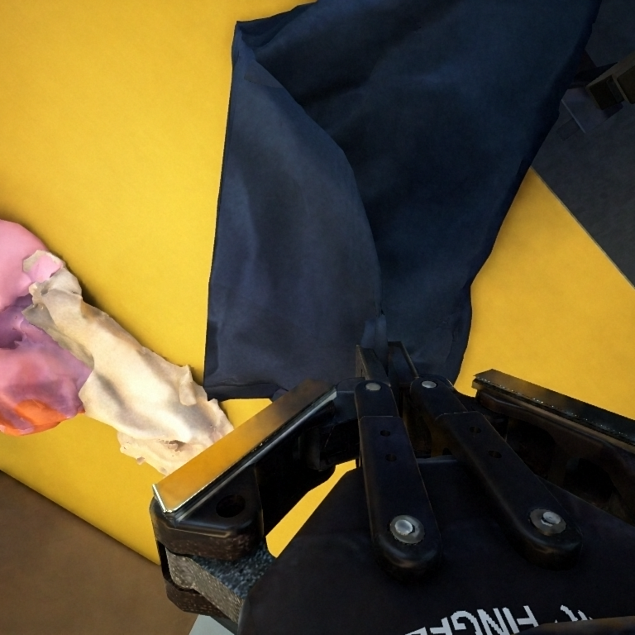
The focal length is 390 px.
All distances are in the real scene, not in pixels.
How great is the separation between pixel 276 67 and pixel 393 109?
2.91 inches

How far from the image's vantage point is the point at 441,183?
0.236 meters

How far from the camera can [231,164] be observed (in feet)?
0.569

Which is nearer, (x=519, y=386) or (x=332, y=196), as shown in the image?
(x=519, y=386)

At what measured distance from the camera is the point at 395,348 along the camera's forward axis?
6.24 inches

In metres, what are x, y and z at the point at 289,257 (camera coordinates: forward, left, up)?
(0.173, 0.012, 0.027)

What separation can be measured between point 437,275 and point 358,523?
212 millimetres

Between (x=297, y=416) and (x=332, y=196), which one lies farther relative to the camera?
(x=332, y=196)

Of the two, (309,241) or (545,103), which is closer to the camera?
(309,241)

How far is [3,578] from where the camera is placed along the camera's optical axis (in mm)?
542

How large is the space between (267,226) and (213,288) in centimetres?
5.0

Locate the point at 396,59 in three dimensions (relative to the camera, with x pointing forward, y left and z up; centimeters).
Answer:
(21.4, -4.4, 14.2)

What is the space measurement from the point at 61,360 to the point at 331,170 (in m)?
0.361

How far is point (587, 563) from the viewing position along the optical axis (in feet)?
0.222

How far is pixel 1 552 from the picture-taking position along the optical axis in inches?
22.04

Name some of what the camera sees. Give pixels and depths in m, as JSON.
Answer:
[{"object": "cream white clothing", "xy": [164, 393], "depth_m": 0.376}]

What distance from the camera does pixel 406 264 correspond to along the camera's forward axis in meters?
0.267

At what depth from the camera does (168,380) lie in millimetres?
381
